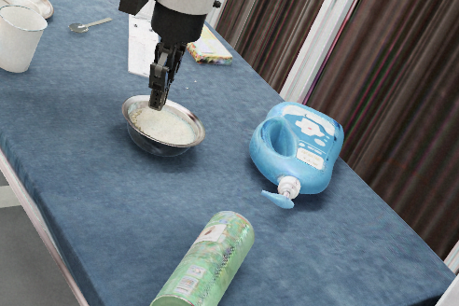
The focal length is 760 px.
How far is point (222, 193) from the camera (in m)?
1.144
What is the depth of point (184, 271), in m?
0.884
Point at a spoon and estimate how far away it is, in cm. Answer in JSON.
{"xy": [76, 27], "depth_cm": 139.1}
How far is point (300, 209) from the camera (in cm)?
118.7
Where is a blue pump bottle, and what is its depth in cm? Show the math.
Location: (306, 147)
Endpoints: (253, 131), (335, 161)
Size in pixels = √((335 - 253)² + (161 - 131)²) = 87 px
True size ≈ 14.4 cm
Distance = focal length · true size / size in pixels = 760 · 14.4 / 87 = 125.8 cm
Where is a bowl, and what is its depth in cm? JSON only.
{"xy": [137, 135], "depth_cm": 113.5}
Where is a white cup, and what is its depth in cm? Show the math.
Location: (22, 20)
Endpoints: (0, 67), (27, 7)
Size in pixels = √((27 - 0)² + (67 - 7)²) = 66 px
True size ≈ 10.4 cm
Distance = focal length · true size / size in pixels = 760 · 10.4 / 66 = 119.8 cm
